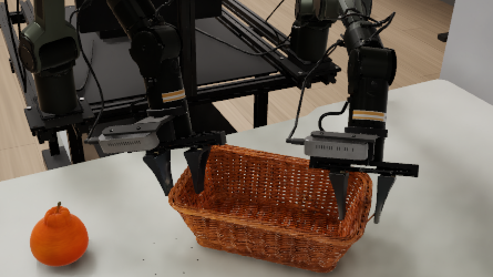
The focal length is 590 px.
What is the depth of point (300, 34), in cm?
140.3
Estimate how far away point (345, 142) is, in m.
0.82
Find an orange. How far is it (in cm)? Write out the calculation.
Pixel: (58, 235)
Opposite edges: (38, 221), (79, 258)
Span in pixels = √((79 - 38)² + (258 - 221)²) = 55 px
True span ≈ 8.1 cm
Distance from the camera = focal length · true span / span in pixels = 590 · 8.1 / 55 = 86.9 cm
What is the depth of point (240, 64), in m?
1.52
